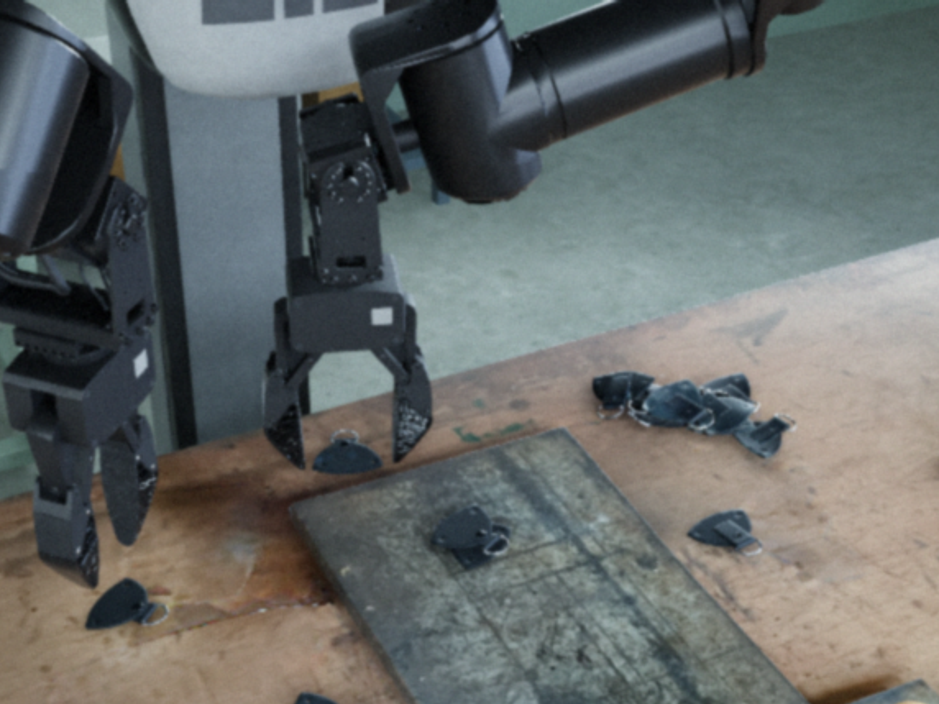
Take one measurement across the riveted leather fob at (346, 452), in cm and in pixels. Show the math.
Actual size ≈ 4.2 cm
Edges: (320, 452), (375, 452)
Apparent size = 375 − 320 = 55 px
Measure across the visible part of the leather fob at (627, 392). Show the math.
Actual size ≈ 4.1 cm
Edges: (598, 398), (648, 388)
Apparent size = √((648 − 598)² + (398 − 388)²) = 51 px
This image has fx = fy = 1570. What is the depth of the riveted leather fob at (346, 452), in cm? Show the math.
Depth = focal length × actual size / apparent size = 1570 × 4.2 / 55 = 119.9 cm
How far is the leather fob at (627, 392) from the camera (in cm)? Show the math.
Depth = focal length × actual size / apparent size = 1570 × 4.1 / 51 = 126.2 cm
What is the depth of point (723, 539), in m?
1.130
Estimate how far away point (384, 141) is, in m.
0.997
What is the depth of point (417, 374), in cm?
113.3
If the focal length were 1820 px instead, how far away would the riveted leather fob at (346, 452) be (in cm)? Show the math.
Depth = focal length × actual size / apparent size = 1820 × 4.2 / 55 = 139.0 cm
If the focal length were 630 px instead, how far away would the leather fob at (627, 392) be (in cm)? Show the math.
Depth = focal length × actual size / apparent size = 630 × 4.1 / 51 = 50.6 cm
